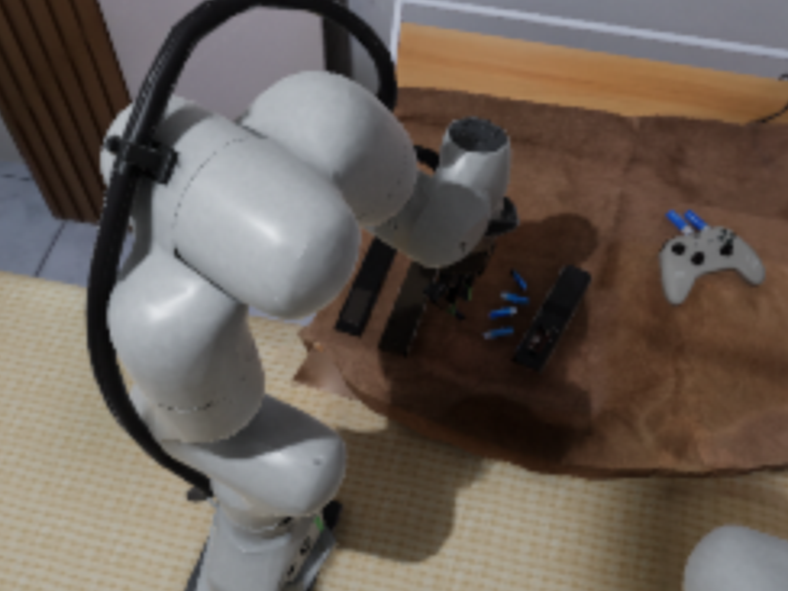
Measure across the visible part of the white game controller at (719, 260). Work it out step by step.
Real size ≈ 14.7 cm
Edge pixels: (662, 274), (755, 252)
Size in pixels = √((755 − 662)² + (274 − 252)²) = 96 px
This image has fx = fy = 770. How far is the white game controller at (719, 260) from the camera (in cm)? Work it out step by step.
Depth = focal length × real size ÷ size in pixels = 770 × 14.7 ÷ 96 = 117.9 cm
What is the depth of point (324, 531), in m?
1.129
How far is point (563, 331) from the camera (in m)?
1.196
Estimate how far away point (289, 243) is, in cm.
52.1
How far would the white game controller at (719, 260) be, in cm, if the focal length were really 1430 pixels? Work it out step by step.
Depth = focal length × real size ÷ size in pixels = 1430 × 14.7 ÷ 96 = 219.0 cm
